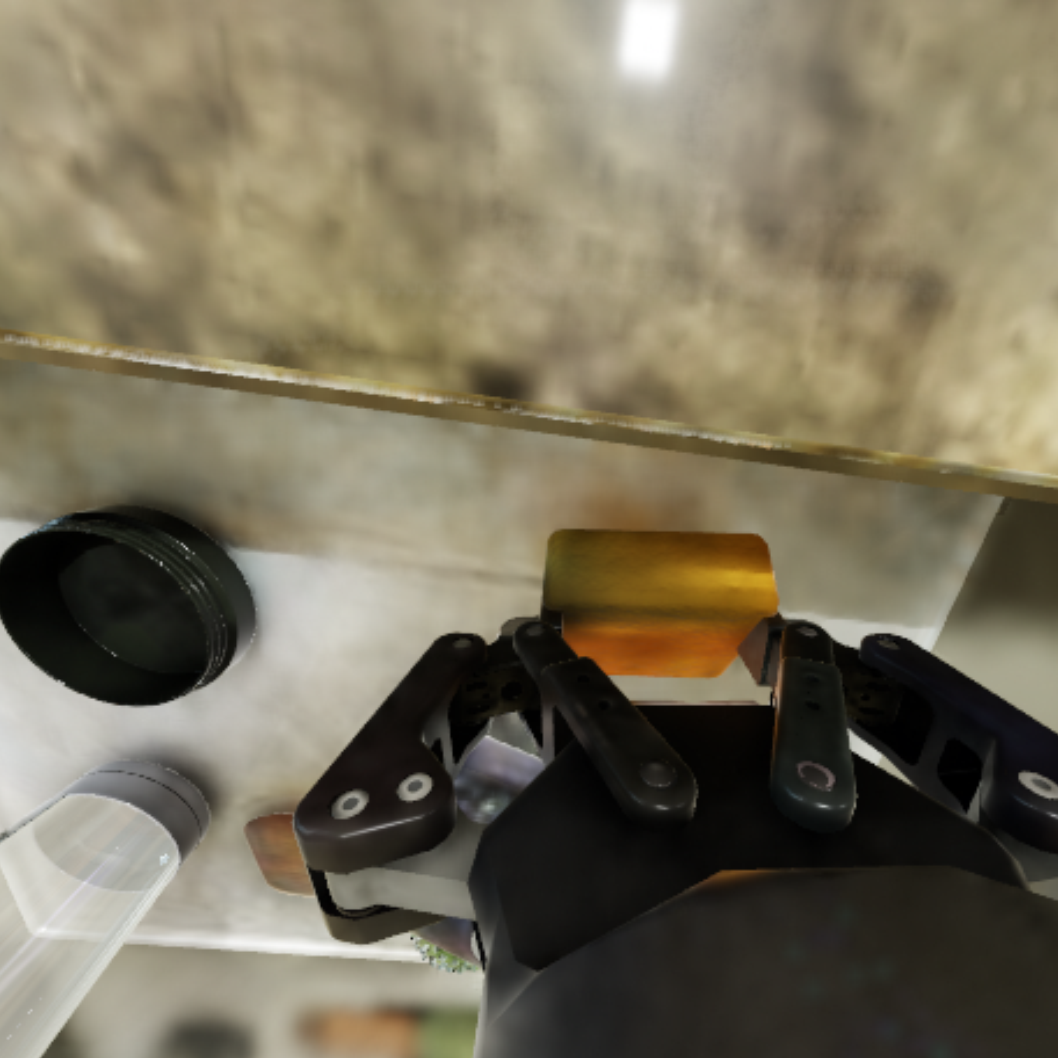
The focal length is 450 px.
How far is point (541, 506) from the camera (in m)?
0.211
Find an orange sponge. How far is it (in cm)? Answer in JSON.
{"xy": [706, 613], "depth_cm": 13.4}
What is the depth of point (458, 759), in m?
0.108
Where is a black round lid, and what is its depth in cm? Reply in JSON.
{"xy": [117, 641], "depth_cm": 23.1}
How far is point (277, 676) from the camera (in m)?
0.247
